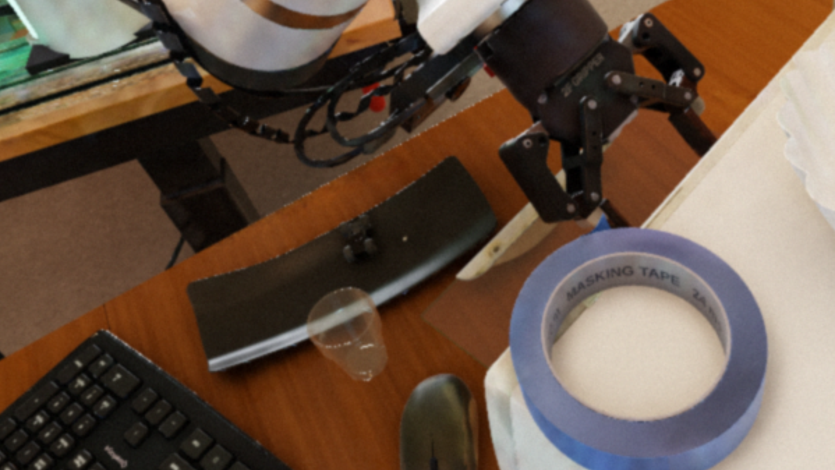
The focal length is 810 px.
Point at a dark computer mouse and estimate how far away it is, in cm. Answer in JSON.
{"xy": [432, 427], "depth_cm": 55.2}
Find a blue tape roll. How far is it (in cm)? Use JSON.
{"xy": [634, 448], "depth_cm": 30.8}
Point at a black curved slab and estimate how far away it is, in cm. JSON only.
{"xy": [400, 232], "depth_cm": 70.8}
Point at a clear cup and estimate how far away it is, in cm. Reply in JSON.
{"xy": [353, 320], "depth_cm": 62.7}
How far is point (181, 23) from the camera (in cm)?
49.1
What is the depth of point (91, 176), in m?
2.132
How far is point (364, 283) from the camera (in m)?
0.684
